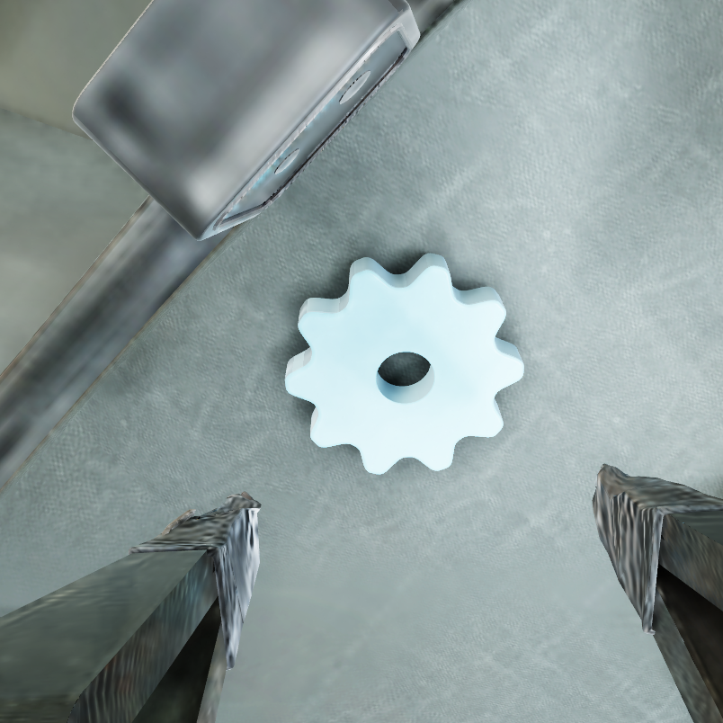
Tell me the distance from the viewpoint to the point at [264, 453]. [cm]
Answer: About 19.4 cm
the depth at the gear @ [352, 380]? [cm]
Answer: About 17.5 cm
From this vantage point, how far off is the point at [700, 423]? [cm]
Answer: About 19.2 cm
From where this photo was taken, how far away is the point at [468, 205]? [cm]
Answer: About 16.8 cm
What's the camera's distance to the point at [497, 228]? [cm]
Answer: About 17.0 cm
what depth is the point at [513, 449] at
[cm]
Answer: About 19.5 cm
